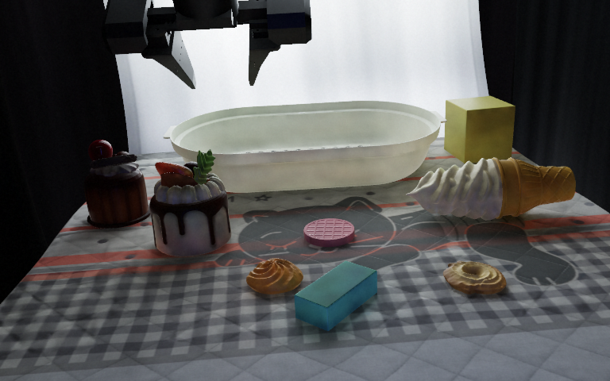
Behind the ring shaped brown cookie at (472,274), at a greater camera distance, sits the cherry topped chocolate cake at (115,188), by 0.110 metres.
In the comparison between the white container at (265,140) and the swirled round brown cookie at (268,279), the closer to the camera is the swirled round brown cookie.
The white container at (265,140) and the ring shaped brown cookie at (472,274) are 0.404 metres apart.
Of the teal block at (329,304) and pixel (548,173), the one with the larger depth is pixel (548,173).
